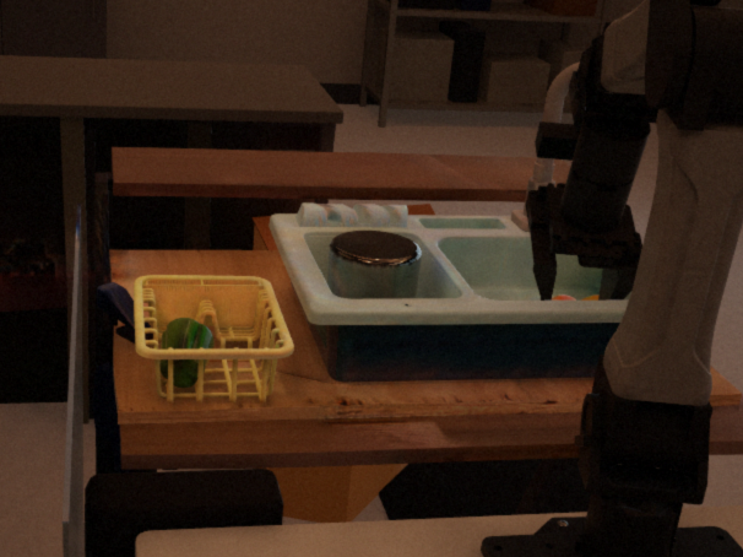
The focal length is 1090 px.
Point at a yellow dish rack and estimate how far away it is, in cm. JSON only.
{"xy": [217, 299], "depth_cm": 104.3}
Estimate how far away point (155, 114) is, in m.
2.085
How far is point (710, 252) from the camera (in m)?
0.690
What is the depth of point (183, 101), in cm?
213.9
